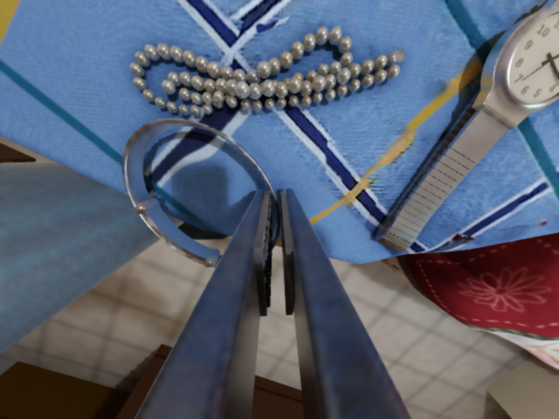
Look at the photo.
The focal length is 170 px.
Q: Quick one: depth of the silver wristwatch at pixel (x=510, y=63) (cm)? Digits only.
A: 7
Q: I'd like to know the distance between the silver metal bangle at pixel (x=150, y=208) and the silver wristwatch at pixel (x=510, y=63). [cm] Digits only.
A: 17
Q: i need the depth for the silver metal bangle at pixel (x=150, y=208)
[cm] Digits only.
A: 8
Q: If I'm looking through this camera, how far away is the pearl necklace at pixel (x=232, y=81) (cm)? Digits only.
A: 7
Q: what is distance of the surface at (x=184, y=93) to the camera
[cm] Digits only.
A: 8
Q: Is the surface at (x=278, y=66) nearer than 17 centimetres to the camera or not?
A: yep
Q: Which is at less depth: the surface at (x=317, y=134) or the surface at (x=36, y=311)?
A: surface at (x=317, y=134)
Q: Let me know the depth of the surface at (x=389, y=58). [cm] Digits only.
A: 8
